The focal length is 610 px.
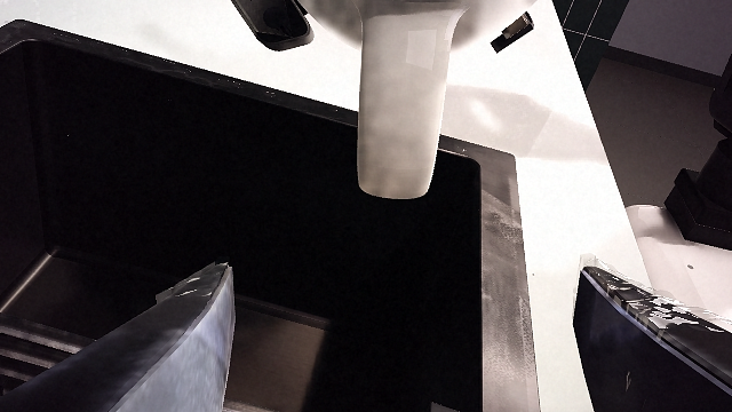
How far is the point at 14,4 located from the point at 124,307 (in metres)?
0.272

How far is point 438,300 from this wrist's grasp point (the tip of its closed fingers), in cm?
38.5

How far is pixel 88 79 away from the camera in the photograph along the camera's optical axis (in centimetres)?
47.5

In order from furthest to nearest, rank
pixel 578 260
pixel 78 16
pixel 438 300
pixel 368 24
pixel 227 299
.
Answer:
pixel 78 16
pixel 438 300
pixel 578 260
pixel 368 24
pixel 227 299

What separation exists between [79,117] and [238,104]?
5.43 inches

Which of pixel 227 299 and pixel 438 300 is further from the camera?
pixel 438 300

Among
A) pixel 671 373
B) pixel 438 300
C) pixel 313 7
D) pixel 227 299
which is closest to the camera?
pixel 671 373

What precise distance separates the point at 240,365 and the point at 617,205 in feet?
1.098

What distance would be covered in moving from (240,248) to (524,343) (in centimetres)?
30.5

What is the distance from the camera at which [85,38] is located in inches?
18.87

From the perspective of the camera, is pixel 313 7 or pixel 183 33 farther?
pixel 183 33

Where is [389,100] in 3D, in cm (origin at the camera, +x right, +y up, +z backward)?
(0.5, 2.1, -12.3)

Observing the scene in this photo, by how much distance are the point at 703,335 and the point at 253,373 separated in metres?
0.493

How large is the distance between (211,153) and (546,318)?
294 mm

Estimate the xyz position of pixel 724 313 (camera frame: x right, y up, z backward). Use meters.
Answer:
(0.273, -0.081, -0.466)

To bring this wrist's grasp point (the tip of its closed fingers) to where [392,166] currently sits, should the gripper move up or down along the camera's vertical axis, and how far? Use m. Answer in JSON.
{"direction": "up", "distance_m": 0.023}

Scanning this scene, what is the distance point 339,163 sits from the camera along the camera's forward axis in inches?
19.05

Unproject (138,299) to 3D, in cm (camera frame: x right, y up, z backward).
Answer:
(-20.8, -8.5, -56.0)

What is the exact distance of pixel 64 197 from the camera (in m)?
0.547

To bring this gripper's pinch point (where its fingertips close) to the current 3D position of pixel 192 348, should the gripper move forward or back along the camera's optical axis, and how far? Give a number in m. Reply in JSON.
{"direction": "back", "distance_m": 0.024}

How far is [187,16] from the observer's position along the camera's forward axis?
56.3cm

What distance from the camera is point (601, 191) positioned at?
47.3 cm

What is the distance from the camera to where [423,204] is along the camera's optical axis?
0.494 m

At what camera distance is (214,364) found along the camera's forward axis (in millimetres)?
80

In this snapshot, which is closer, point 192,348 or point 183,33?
point 192,348

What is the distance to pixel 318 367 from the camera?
1.786 ft

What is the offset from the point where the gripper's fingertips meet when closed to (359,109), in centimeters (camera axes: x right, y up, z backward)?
(-0.7, 3.4, -3.2)
